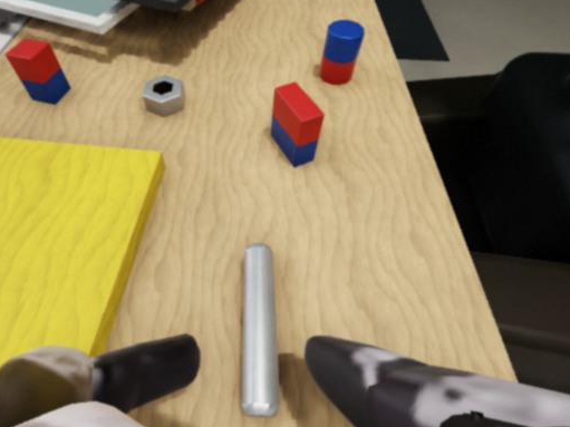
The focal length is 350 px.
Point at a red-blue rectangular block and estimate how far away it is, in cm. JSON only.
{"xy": [296, 118], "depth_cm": 15.3}
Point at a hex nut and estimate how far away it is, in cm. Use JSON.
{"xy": [165, 100], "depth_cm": 19.1}
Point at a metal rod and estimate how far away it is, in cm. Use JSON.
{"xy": [263, 385], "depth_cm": 10.6}
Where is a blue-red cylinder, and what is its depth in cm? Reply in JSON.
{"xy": [337, 45], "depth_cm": 19.4}
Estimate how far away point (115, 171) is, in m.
0.160
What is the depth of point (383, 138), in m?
0.185
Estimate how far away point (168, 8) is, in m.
0.194
